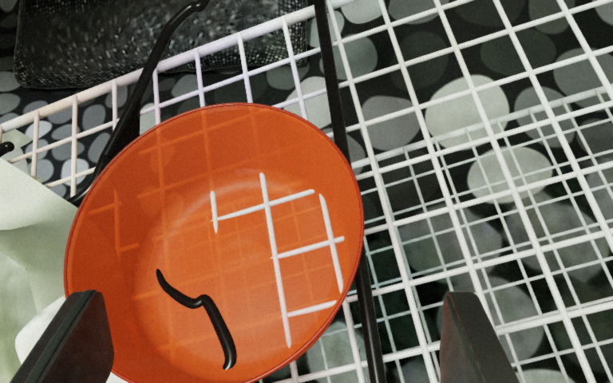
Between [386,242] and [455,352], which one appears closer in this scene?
[455,352]

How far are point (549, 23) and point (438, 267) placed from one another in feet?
1.333

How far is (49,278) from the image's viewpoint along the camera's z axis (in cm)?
24.0

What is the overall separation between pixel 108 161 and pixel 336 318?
13.97 inches

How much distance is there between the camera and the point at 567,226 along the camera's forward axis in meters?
0.537

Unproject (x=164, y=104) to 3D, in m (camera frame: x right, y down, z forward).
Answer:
(-0.080, -0.049, 0.293)

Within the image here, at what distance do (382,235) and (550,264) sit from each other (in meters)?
0.176

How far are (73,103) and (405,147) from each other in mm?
266

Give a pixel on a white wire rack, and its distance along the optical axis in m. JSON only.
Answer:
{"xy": [531, 278], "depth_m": 0.385}

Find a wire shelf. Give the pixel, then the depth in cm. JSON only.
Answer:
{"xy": [332, 5], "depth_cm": 29.1}

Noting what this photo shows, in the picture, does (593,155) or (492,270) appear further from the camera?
(492,270)

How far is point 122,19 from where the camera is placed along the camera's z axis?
71.9cm

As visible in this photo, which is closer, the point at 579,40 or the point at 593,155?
the point at 579,40

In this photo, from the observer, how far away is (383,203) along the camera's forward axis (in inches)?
9.18

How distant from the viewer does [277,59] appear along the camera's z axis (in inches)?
27.71

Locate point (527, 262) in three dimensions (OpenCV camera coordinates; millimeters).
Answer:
(224, 72, 529)

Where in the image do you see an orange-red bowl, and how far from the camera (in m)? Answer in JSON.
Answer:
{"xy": [187, 161], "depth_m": 0.247}

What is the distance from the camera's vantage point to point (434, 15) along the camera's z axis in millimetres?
674

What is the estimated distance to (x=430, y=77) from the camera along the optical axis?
25.96 inches

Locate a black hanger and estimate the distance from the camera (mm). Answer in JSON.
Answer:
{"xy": [130, 124], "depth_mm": 291}

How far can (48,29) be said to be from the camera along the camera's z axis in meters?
0.754
